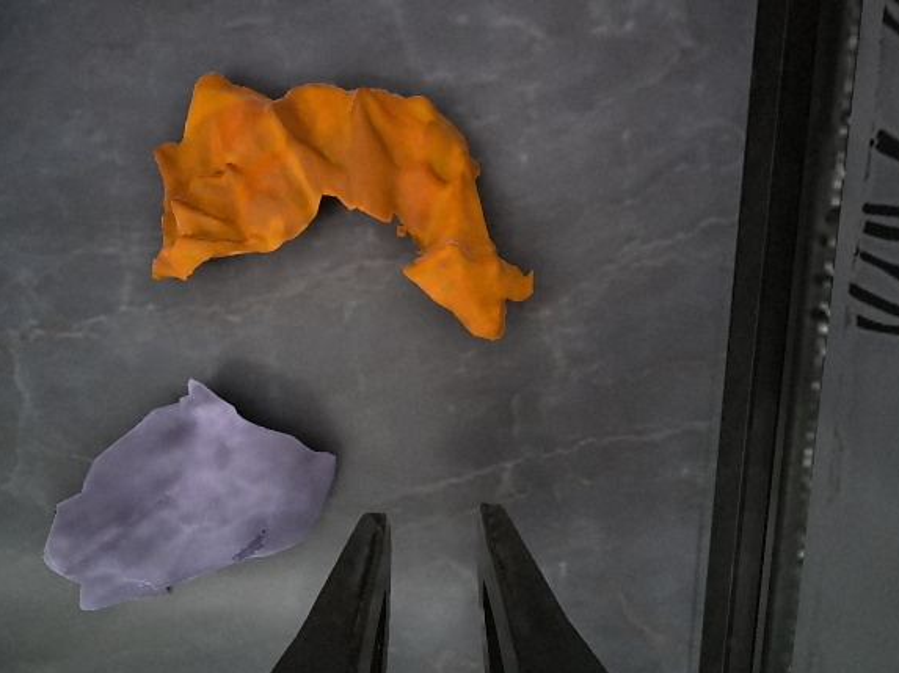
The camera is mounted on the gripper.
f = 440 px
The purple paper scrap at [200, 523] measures 0.04 meters across.
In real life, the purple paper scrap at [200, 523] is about 0.06 meters long.
